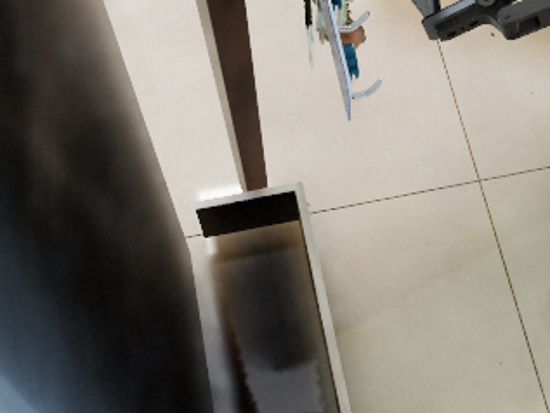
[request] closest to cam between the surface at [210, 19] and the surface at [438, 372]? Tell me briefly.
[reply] The surface at [210, 19], I think.
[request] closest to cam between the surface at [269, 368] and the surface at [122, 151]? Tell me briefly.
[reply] The surface at [122, 151], I think.
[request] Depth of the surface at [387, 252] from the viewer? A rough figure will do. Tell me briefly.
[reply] Roughly 1.7m.
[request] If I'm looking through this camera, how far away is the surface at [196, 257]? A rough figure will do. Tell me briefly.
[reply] Estimated at 1.7m.
